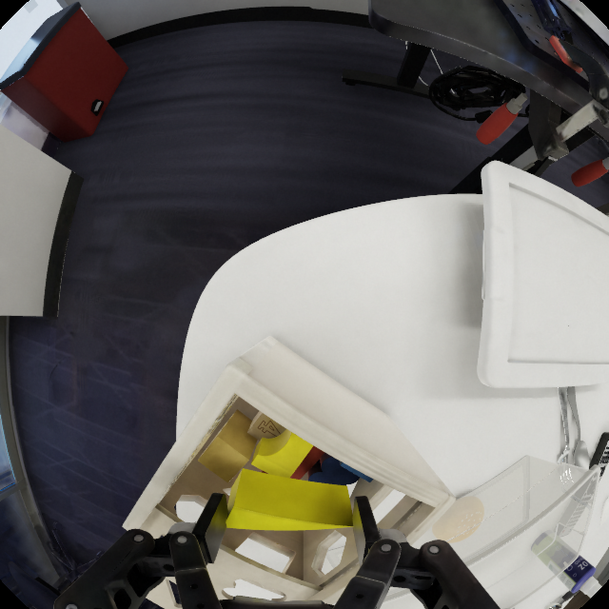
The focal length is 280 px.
Please report the distance between the lens and the tall yellow block at (225, 464). Answer in centimetres. Answer in JSON.
Answer:
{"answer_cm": 17.7}
Please report the distance between the lens and the red bin at (74, 84). Answer in centimetres. Answer in JSON.
Answer:
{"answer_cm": 75.2}
Please report the distance between the lens and the metal spoon at (580, 461). Answer in centimetres. Answer in JSON.
Answer:
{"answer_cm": 23.8}
Please report the distance between the lens and the spot at (486, 343). Answer in centimetres. Answer in JSON.
Answer:
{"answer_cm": 18.8}
